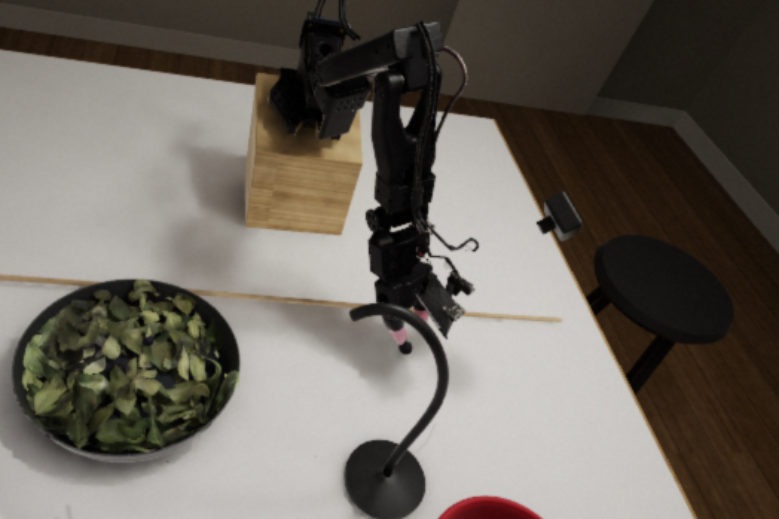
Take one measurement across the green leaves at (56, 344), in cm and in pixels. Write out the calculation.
Physical size: about 6.1 cm
Opposite edges: (24, 360), (78, 334)
Apparent size = sqrt((78 - 24)^2 + (360 - 334)^2) = 60 px
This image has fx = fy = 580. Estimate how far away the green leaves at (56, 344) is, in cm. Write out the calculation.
Distance from the camera = focal length * physical size / apparent size = 580 * 6.1 / 60 = 59.0 cm
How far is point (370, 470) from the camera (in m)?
0.58
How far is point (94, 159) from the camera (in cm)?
81.0
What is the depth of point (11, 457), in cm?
52.7
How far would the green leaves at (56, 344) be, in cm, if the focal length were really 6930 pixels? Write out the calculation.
Distance from the camera = focal length * physical size / apparent size = 6930 * 6.1 / 60 = 704.5 cm
